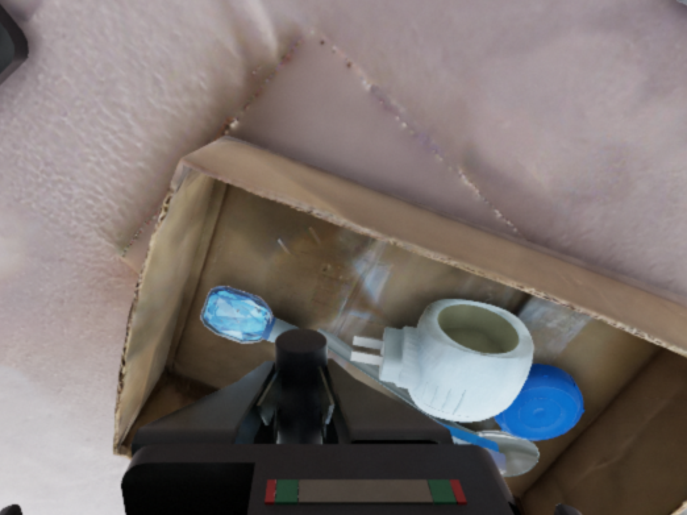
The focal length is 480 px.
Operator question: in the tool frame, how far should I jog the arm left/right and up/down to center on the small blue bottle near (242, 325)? The in-plane displacement from the gripper axis to the small blue bottle near (242, 325) amounts to 1.4in left and 0.9in down.
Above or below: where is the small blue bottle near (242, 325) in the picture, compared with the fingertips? The small blue bottle near (242, 325) appears above the fingertips in the picture.
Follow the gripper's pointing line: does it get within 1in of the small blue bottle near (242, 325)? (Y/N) N
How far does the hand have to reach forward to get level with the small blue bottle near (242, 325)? To be level with the small blue bottle near (242, 325), the gripper must still advance 3.5in.
